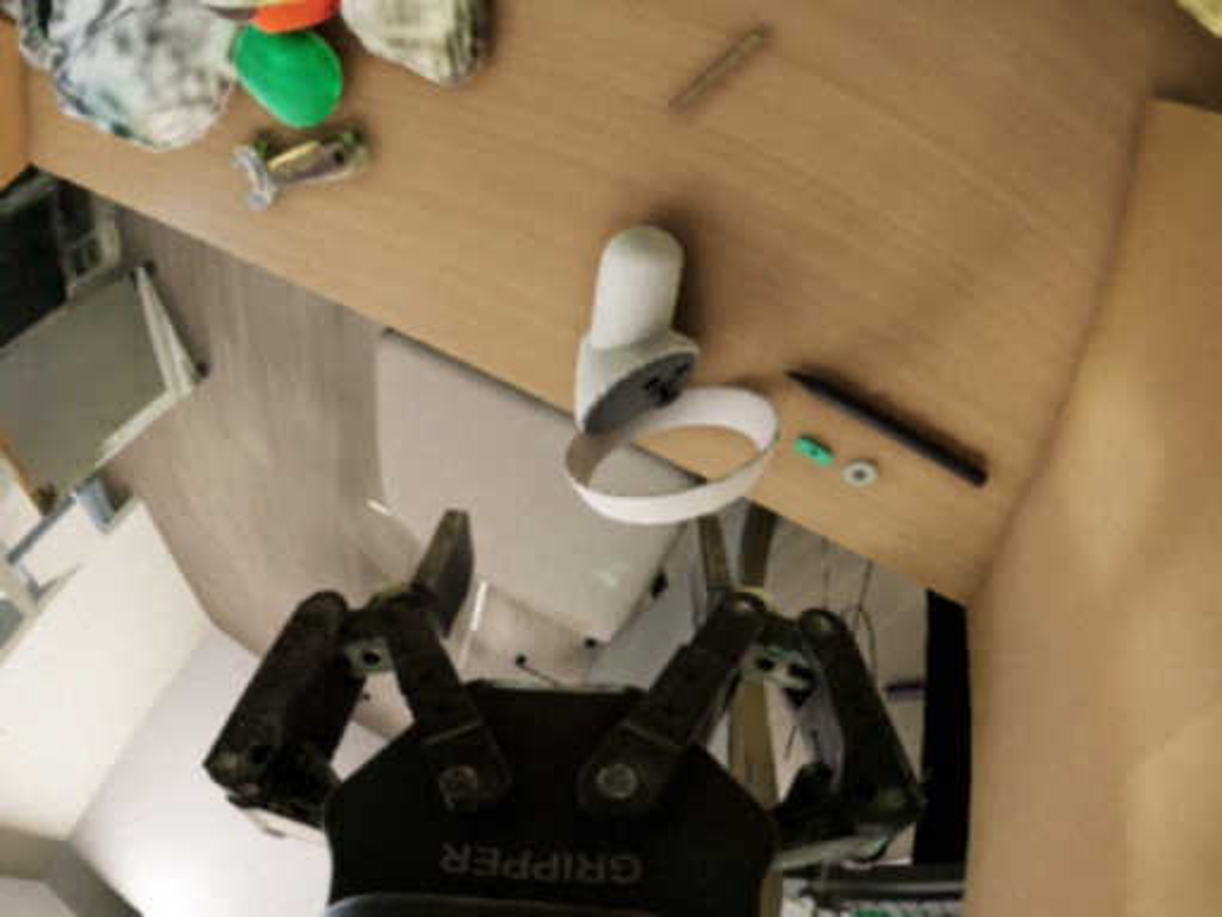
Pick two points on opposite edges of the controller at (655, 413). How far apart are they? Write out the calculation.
Real span ≈ 10.8 cm
Endpoints: (594, 312), (713, 510)
Span in pixels = sqrt((713 - 594)^2 + (510 - 312)^2) = 231 px
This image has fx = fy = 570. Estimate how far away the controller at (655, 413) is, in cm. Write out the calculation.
Depth = focal length * real span / span in pixels = 570 * 10.8 / 231 = 26.6 cm
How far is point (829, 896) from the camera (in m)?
0.43
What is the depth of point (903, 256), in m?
0.23
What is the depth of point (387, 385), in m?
0.66
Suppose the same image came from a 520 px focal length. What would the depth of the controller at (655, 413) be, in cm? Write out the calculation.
Depth = focal length * real span / span in pixels = 520 * 10.8 / 231 = 24.3 cm
